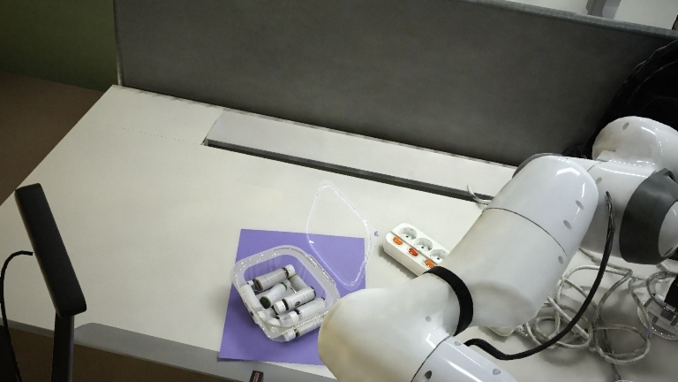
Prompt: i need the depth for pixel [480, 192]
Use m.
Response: 1.60

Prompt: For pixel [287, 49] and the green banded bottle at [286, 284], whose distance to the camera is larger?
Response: pixel [287, 49]

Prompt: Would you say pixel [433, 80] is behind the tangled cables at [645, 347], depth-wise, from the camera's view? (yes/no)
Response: yes

